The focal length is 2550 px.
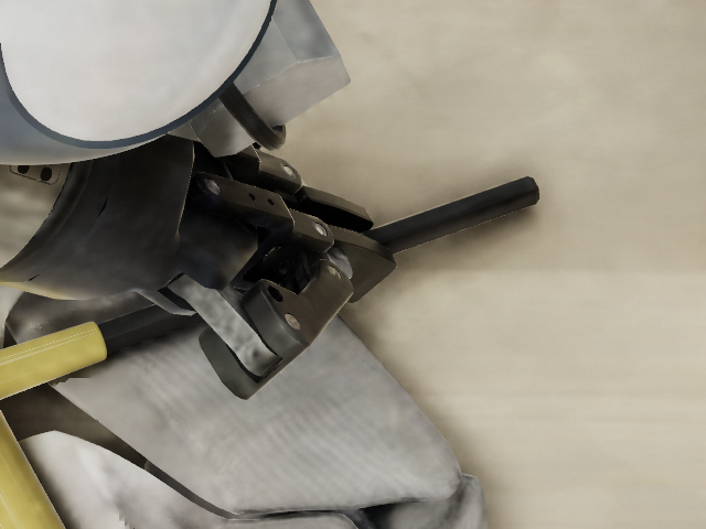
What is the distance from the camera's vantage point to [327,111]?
0.850m

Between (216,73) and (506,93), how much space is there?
34.1 centimetres

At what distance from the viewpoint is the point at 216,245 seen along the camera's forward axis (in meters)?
0.722

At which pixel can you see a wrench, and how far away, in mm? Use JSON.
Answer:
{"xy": [24, 371], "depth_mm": 778}

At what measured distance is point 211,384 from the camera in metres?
0.791

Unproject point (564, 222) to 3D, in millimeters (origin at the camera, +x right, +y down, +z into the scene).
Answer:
(70, -14, 844)

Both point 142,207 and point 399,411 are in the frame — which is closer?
point 142,207

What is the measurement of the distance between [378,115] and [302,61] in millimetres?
233

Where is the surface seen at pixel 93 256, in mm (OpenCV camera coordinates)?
(-70, -2, 685)

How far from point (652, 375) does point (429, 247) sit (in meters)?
0.084

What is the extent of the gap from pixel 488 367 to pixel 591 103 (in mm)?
99

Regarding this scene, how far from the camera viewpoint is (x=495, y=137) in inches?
33.51

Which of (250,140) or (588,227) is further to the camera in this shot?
(588,227)

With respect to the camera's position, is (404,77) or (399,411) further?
(404,77)

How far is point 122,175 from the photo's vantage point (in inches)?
26.66

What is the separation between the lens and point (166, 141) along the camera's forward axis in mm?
690

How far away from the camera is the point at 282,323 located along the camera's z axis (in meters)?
0.715

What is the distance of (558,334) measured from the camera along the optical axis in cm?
83.3
